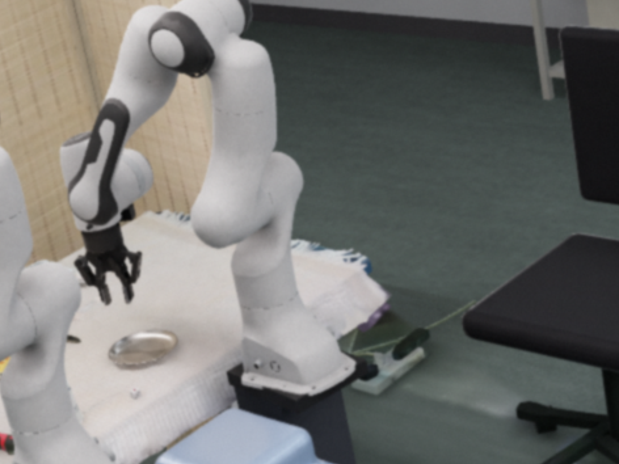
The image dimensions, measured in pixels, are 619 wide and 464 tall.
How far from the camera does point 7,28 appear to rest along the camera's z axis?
4.128m

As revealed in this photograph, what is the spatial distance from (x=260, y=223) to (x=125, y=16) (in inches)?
44.22

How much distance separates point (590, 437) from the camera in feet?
13.981

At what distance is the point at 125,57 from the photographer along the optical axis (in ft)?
10.364

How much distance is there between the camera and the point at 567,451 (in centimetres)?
422.2

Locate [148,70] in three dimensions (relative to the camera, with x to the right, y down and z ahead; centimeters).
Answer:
(-27.9, -28.1, 314.8)

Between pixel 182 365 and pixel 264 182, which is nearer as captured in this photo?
pixel 264 182

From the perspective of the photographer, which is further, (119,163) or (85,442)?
(119,163)

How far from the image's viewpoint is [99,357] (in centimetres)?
356.4

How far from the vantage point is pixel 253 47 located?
3069 millimetres

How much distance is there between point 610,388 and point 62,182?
137.4cm

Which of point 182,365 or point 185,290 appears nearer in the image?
point 182,365

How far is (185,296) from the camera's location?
375.1 centimetres

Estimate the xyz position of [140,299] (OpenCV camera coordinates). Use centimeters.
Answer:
(-35.1, 14.1, 377.9)

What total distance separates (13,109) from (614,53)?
137.7 cm

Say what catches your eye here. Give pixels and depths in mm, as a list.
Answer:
- socket strip (384, 370): 4862 mm
- round steel dish (140, 346): 3569 mm

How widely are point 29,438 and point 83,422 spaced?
342mm

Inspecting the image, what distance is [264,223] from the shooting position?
3.204 m
